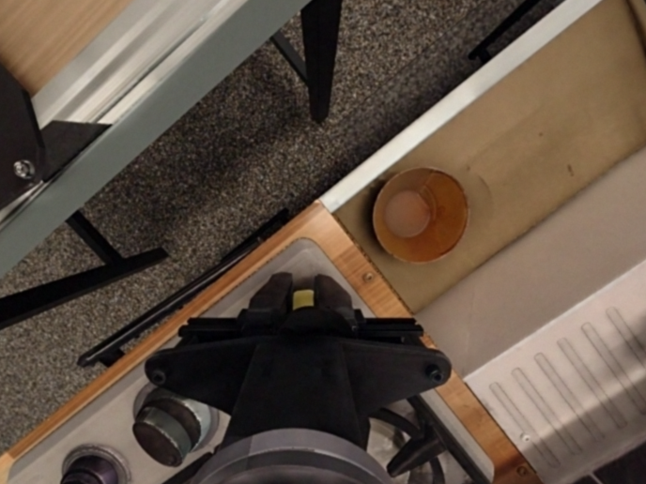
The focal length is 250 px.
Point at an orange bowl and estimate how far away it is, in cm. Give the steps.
Pixel: (435, 198)
Edge pixels: (372, 214), (470, 214)
Apparent size = 470 - 372 = 98 px
Physical size ≈ 8.6 cm
Distance = focal length × physical size / apparent size = 250 × 8.6 / 98 = 21.9 cm
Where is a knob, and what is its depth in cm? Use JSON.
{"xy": [84, 472], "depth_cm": 16.5}
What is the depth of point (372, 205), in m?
0.25
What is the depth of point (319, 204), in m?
0.16
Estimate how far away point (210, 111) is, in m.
0.66
